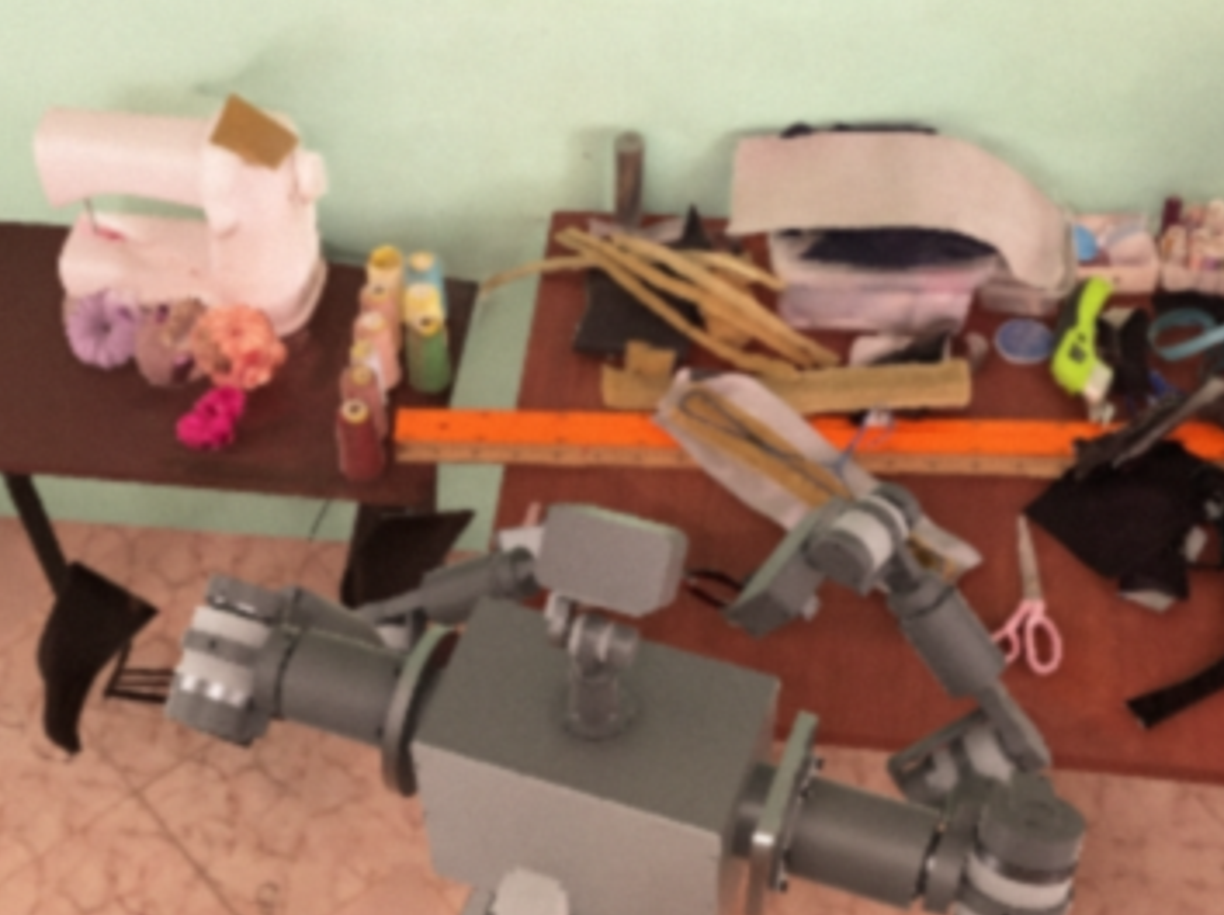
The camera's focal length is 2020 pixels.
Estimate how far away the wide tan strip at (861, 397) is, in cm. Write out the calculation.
True span ≈ 21.7 cm
Opposite edges: (787, 402), (970, 391)
Span in the image = √((970 − 787)² + (402 − 391)²) = 183 px
Distance = focal length × true span ÷ span in the image = 2020 × 21.7 ÷ 183 = 239.5 cm
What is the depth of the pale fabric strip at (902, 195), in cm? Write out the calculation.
True span ≈ 41.8 cm
Opposite edges: (735, 166), (1064, 224)
Span in the image = √((1064 − 735)² + (224 − 166)²) = 334 px
Distance = focal length × true span ÷ span in the image = 2020 × 41.8 ÷ 334 = 252.8 cm
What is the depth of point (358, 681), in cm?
190.1
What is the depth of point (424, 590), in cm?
218.8
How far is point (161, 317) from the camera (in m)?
2.703
